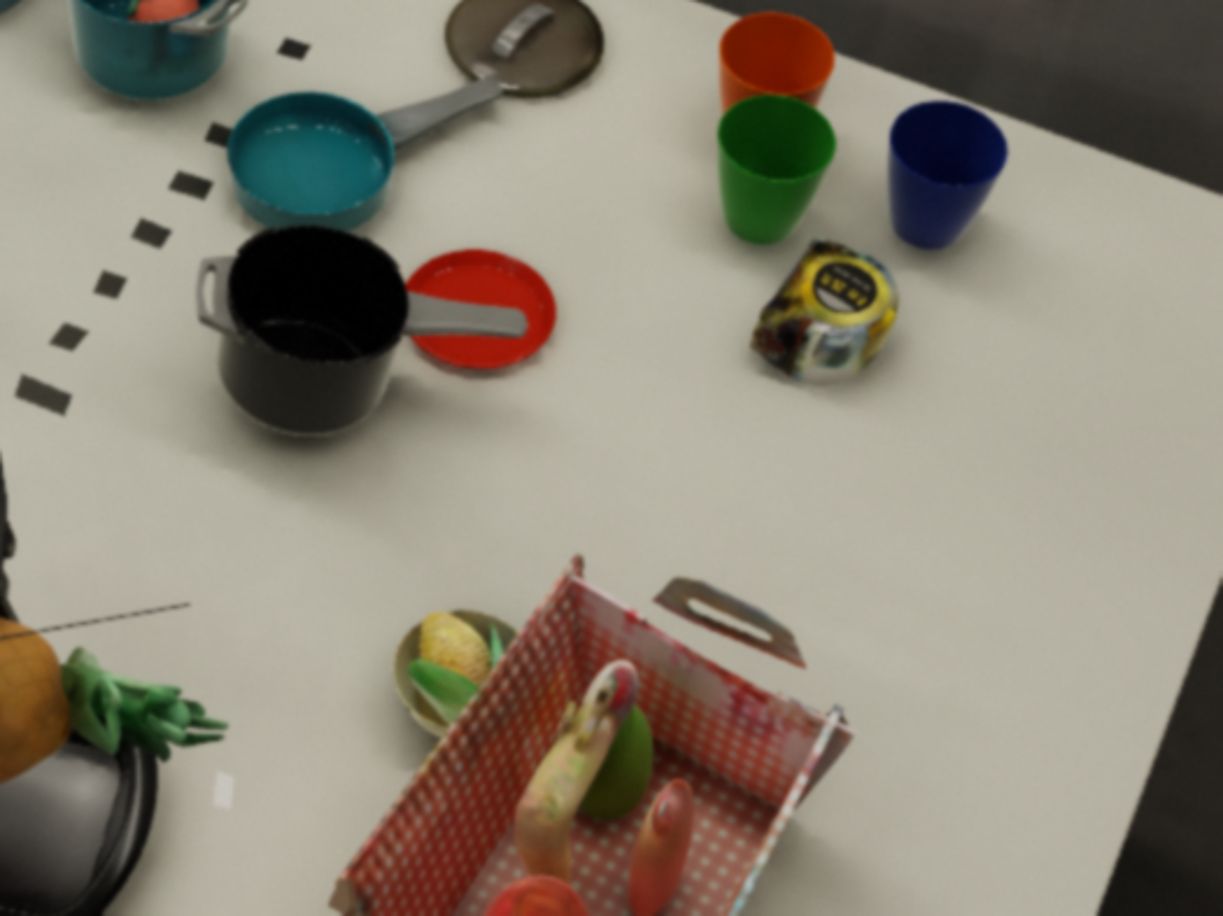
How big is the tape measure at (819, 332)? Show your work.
Real size ≈ 9.5 cm
Edge pixels: (787, 376), (874, 258)
Apparent size = √((874 − 787)² + (376 − 258)²) = 147 px
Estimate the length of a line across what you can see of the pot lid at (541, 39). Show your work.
Real size ≈ 11.4 cm
Edge pixels: (444, 39), (605, 39)
Apparent size = 605 − 444 = 161 px
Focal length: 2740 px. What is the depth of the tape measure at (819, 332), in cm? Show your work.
Distance from the camera = focal length × real size ÷ apparent size = 2740 × 9.5 ÷ 147 = 177.1 cm
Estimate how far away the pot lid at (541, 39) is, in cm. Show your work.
Distance from the camera = focal length × real size ÷ apparent size = 2740 × 11.4 ÷ 161 = 194.0 cm
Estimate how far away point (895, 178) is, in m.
1.792
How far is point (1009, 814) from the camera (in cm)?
157.0
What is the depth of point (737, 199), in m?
1.792
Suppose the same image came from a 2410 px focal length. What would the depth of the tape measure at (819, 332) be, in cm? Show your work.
Distance from the camera = focal length × real size ÷ apparent size = 2410 × 9.5 ÷ 147 = 155.7 cm
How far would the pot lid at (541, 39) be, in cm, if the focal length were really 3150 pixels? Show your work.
Distance from the camera = focal length × real size ÷ apparent size = 3150 × 11.4 ÷ 161 = 223.0 cm
